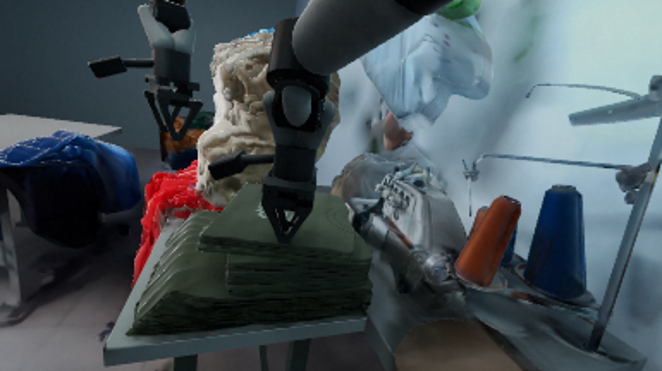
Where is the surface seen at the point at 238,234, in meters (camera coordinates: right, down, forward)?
(-0.139, 0.074, 0.441)

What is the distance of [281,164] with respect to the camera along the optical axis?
0.37 metres

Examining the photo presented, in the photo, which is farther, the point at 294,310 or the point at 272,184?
the point at 294,310

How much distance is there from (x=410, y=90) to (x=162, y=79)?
0.54m

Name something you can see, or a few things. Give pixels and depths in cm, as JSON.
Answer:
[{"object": "grey overlock sewing machine", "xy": [415, 224], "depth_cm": 60.8}]

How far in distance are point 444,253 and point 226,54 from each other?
70.4cm

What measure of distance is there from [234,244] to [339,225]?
0.19m

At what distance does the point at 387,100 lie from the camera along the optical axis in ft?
2.55

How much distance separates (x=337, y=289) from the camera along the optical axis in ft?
1.58

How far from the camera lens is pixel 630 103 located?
50.9 cm

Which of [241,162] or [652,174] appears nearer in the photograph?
[241,162]

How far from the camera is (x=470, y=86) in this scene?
30.69 inches

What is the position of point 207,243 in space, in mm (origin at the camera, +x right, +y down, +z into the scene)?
(-181, 84, 430)

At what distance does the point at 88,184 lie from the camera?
52.27 inches

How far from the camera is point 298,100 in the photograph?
0.905 feet

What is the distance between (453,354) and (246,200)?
474 millimetres

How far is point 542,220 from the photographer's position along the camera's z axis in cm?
53.8

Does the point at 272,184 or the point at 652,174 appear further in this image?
the point at 652,174
